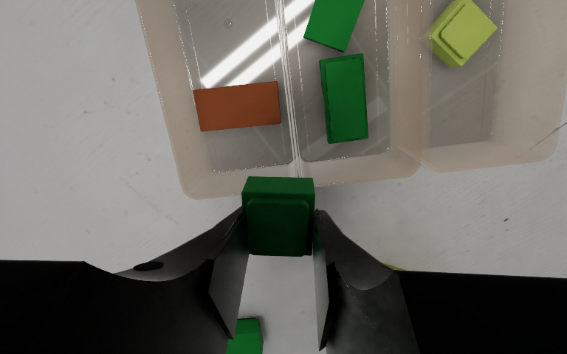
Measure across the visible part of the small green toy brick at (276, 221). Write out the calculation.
Physical size ≈ 3.6 cm
Endpoints: (276, 255), (278, 177)
Size in the image = √((278 − 276)² + (255 − 177)²) = 78 px
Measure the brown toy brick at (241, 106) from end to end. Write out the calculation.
Physical size ≈ 6.5 cm
Endpoints: (196, 111), (279, 102)
Size in the image = √((279 − 196)² + (111 − 102)²) = 83 px
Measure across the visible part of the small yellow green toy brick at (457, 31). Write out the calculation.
Physical size ≈ 3.7 cm
Endpoints: (440, 15), (477, 50)
Size in the image = √((477 − 440)² + (50 − 15)²) = 51 px
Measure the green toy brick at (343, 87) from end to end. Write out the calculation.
Physical size ≈ 6.2 cm
Endpoints: (340, 56), (349, 140)
Size in the image = √((349 − 340)² + (140 − 56)²) = 84 px
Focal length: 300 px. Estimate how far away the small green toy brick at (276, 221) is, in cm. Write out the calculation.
Depth = focal length × physical size ÷ size in the image = 300 × 3.6 ÷ 78 = 13.8 cm
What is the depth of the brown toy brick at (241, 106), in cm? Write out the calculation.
Depth = focal length × physical size ÷ size in the image = 300 × 6.5 ÷ 83 = 23.5 cm
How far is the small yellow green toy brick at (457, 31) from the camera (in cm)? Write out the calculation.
Depth = focal length × physical size ÷ size in the image = 300 × 3.7 ÷ 51 = 21.8 cm
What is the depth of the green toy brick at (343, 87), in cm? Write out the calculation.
Depth = focal length × physical size ÷ size in the image = 300 × 6.2 ÷ 84 = 22.1 cm
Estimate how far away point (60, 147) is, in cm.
26.3
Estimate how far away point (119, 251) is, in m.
0.295
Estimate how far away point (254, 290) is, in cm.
30.6
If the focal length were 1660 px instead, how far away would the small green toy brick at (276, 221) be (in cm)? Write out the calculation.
Depth = focal length × physical size ÷ size in the image = 1660 × 3.6 ÷ 78 = 76.6 cm
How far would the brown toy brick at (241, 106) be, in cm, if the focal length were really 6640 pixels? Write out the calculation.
Depth = focal length × physical size ÷ size in the image = 6640 × 6.5 ÷ 83 = 520.0 cm
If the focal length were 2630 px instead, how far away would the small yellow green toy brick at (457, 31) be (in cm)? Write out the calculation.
Depth = focal length × physical size ÷ size in the image = 2630 × 3.7 ÷ 51 = 190.8 cm
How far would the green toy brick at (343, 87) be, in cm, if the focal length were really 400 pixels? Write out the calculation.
Depth = focal length × physical size ÷ size in the image = 400 × 6.2 ÷ 84 = 29.5 cm
